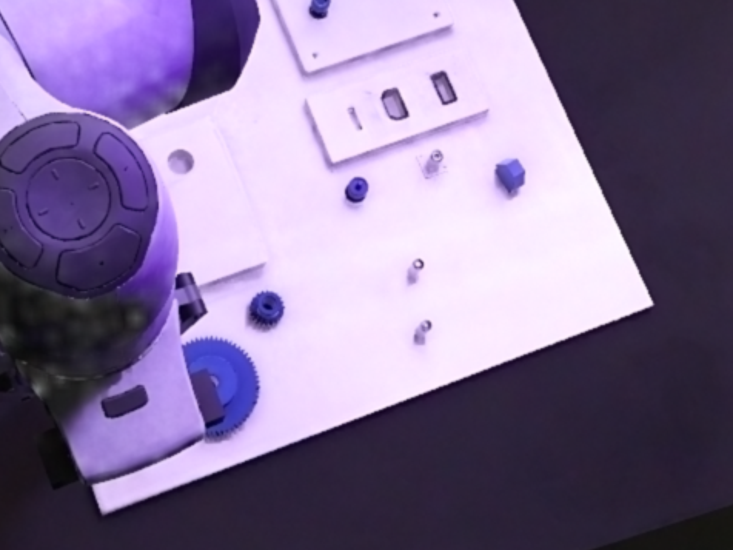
1. Guess how far the point at (26, 171) is from the lens.
535 millimetres
2. Guess how far the point at (188, 387) is from the lens.
676 millimetres
3. Guess how far the point at (48, 108) is from the lens.
547 millimetres
